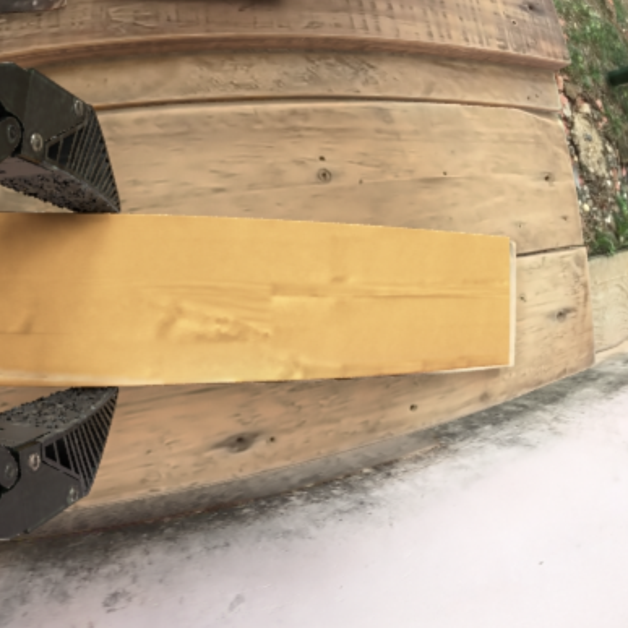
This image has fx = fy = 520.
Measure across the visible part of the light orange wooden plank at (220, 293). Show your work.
True size ~ 6.1 cm
Edges: (220, 217), (220, 382)
Apparent size = 382 - 217 = 165 px
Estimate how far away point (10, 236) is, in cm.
16.5
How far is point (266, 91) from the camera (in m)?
0.258
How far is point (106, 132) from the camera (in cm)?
23.1
